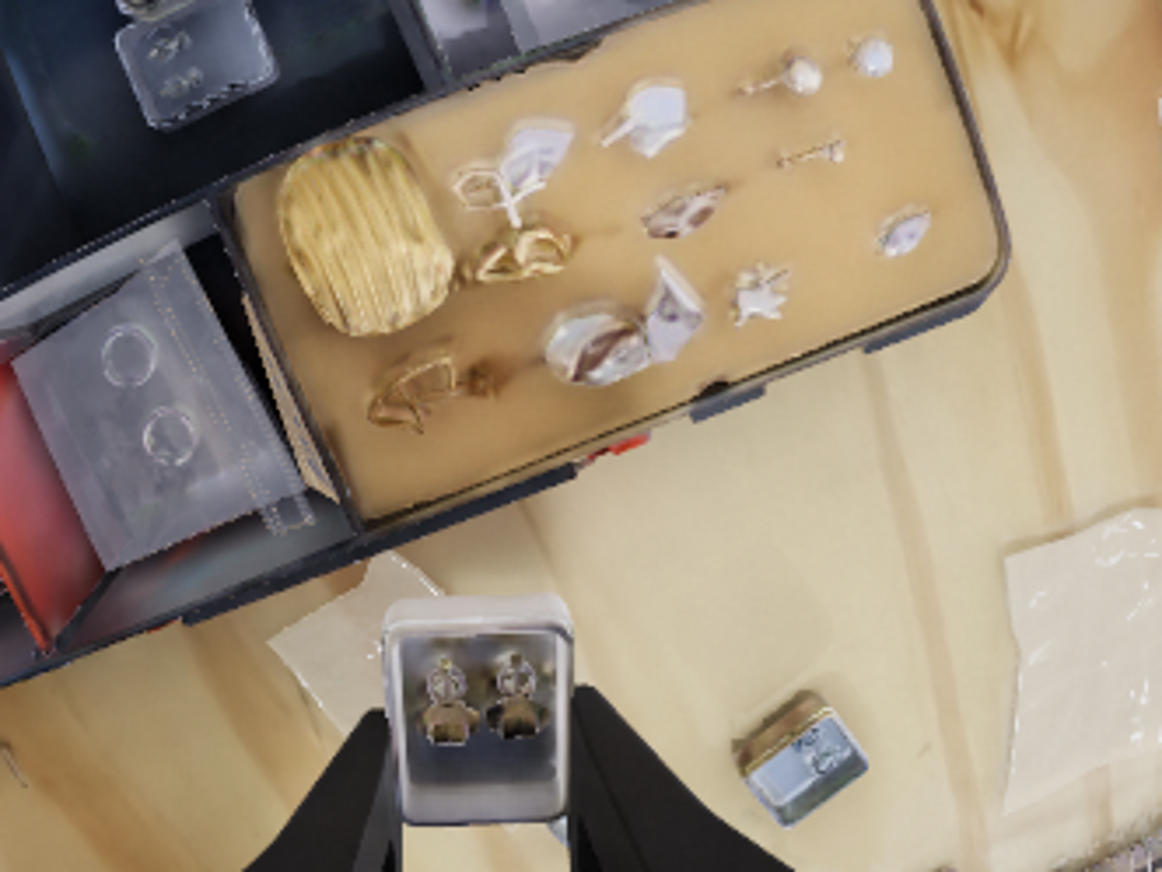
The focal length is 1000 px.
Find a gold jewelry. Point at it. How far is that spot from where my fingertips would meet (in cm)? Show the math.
Where the fingertips would meet: pixel (480, 739), depth ≈ 11.3 cm
Gold jewelry: pixel (397, 246), depth ≈ 12.8 cm
Ahead = object depth - fingertip depth = 12.8 - 11.3 = 1.5 cm
Right of the fingertips ≈ -1.0 cm
Down from the fingertips ≈ -6.1 cm
Straight-line distance = √(ahead² + right² + down²) = √(1.5² + (-1.0)² + (-6.1)²) = 6.4 cm
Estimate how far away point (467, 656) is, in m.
0.110
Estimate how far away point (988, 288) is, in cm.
13.3
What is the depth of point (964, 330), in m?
0.186
